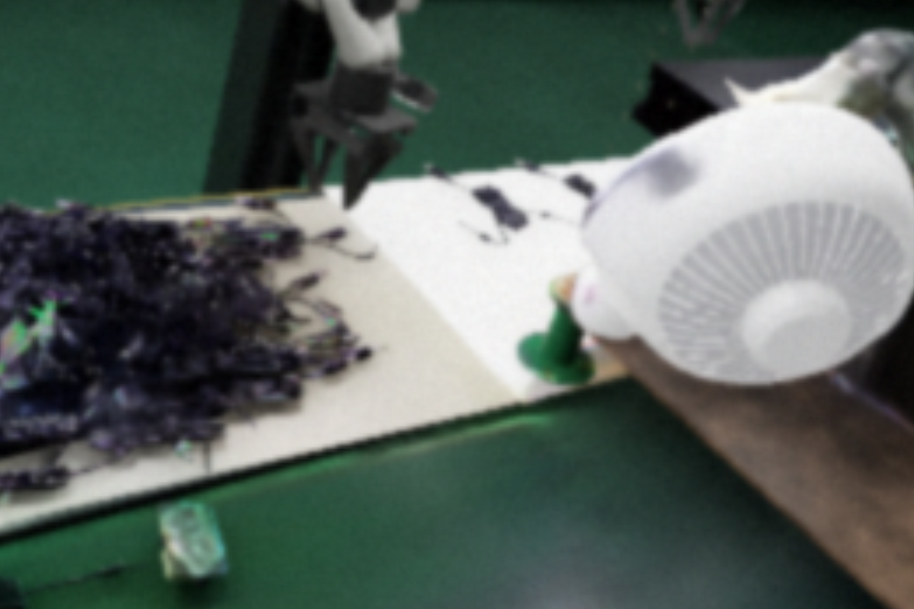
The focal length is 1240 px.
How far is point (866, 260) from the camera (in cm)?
95.5
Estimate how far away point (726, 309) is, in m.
0.958
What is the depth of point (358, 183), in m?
1.176
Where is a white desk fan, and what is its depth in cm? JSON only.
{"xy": [831, 246], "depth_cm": 93.3}
